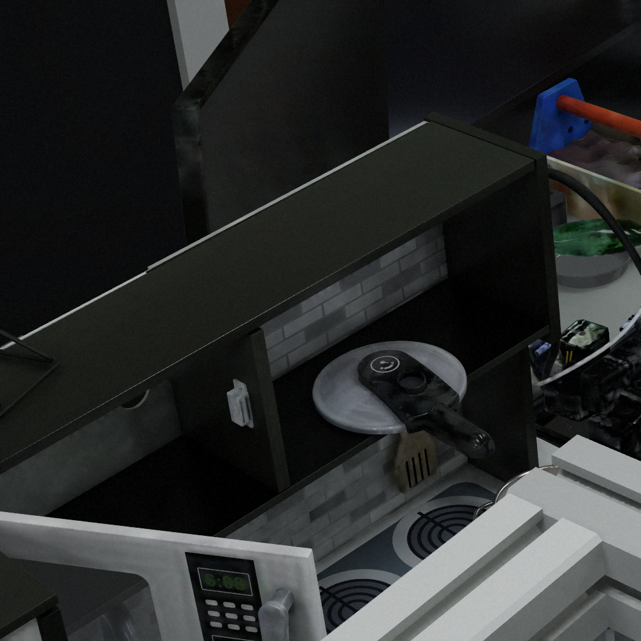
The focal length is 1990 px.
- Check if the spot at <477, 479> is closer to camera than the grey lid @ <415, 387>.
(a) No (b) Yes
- (a) No
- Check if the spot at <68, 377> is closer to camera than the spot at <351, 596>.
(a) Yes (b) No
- (a) Yes
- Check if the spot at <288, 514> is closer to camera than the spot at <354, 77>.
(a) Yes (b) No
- (a) Yes
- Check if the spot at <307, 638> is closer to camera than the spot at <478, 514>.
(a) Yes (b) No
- (a) Yes
